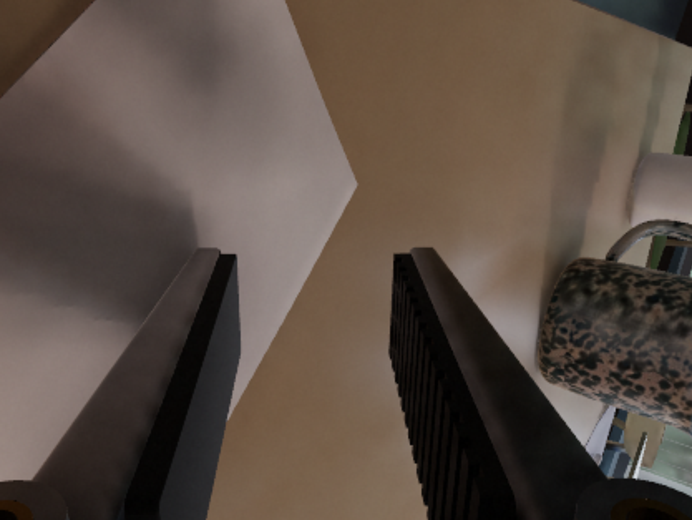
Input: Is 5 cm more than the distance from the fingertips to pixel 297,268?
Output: yes
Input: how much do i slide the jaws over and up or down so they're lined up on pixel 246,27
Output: The move is 1.2 cm to the left and 4.7 cm up.
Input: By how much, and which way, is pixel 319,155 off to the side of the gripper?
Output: About 0.1 cm to the right, I think.
